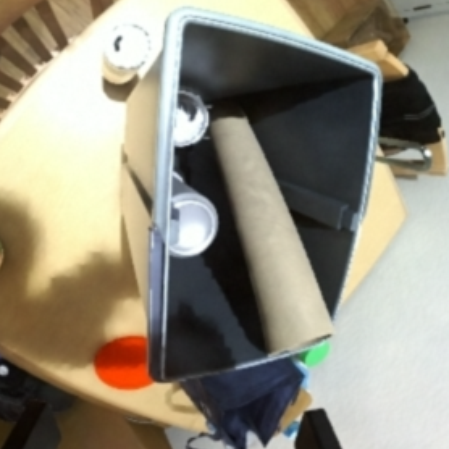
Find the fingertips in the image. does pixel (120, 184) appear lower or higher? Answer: In the image, pixel (120, 184) appears higher than the fingertips.
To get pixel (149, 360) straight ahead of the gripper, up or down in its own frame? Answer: In the tool frame, the vertical direction toward pixel (149, 360) is down.
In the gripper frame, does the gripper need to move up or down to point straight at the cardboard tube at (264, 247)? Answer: In the end effector's frame, pointing straight at the cardboard tube at (264, 247) requires the gripper to move up.
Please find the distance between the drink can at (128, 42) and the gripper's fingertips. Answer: Right now, the drink can at (128, 42) is 34.0 cm from the gripper tips.
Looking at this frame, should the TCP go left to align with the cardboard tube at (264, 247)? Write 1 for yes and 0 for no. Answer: 0
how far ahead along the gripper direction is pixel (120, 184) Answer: The approach depth from the fingertips to pixel (120, 184) is about 40.4 cm.
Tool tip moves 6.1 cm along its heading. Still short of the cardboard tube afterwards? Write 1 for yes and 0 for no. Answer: 1
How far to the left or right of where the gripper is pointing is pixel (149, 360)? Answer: Taken left-right from the claw, pixel (149, 360) is located 2.1 cm to the left.
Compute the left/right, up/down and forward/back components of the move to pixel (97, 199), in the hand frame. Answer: Seen from the gripper's frame, the fingertips reach pixel (97, 199) by moving 15.2 cm to the left, 2.1 cm up and 39.4 cm forward.
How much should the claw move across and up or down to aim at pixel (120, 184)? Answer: The lateral and vertical move bringing the gripper in line with pixel (120, 184) is 11.5 cm to the left and 4.4 cm up.
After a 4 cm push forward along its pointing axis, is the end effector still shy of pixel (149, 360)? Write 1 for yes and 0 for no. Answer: 1
